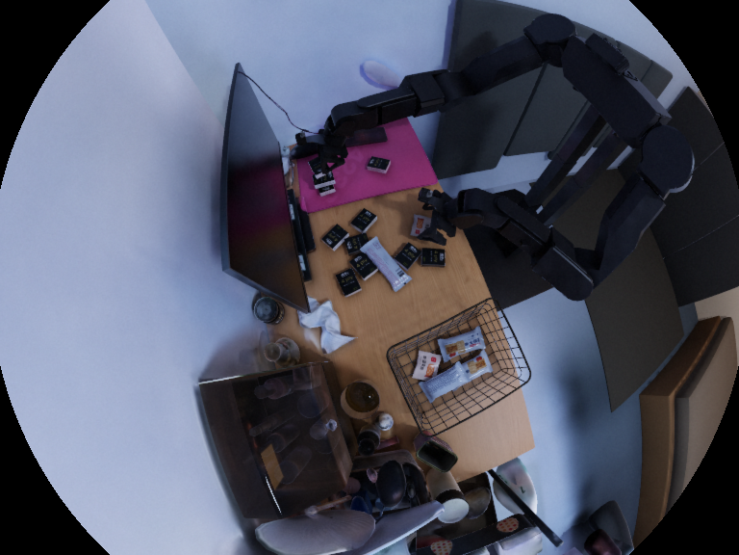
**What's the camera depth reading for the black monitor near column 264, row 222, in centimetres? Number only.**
43.0

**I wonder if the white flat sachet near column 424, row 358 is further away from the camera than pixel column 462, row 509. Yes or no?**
yes

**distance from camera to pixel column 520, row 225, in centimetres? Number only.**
50.5

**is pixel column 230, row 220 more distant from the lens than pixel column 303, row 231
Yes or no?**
no

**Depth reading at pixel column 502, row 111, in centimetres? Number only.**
85.5

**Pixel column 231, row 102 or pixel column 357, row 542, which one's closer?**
pixel column 357, row 542

